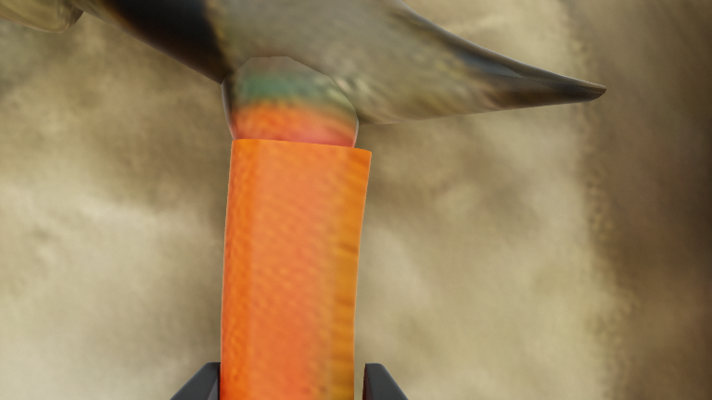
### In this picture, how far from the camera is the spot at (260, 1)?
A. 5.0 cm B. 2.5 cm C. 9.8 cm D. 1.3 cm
C

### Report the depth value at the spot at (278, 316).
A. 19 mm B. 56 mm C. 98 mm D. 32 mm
C

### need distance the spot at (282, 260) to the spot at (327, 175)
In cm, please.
1.5 cm

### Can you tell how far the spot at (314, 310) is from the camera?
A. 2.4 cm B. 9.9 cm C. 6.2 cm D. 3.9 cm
B

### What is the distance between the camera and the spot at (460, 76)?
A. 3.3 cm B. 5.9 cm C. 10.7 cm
C

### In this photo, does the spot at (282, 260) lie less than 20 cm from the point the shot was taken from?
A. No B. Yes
B

